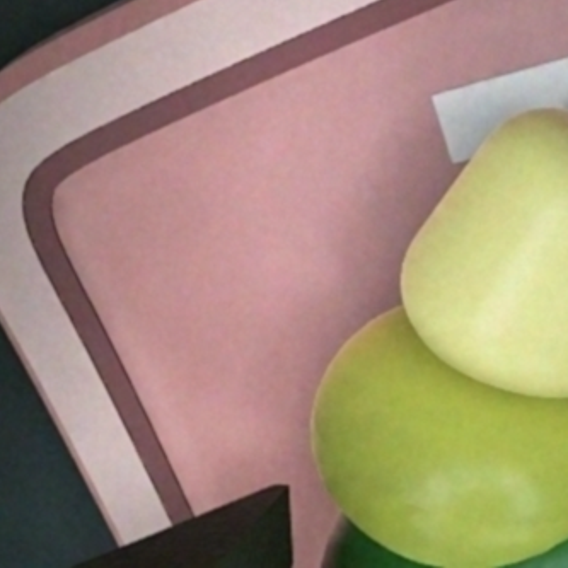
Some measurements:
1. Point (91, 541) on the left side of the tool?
yes
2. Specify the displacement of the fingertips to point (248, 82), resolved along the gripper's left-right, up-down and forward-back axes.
left by 2.6 cm; up by 4.2 cm; forward by 1.0 cm
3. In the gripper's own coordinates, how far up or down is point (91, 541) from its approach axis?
down by 2.4 cm
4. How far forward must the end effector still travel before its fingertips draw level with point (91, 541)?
2.4 cm
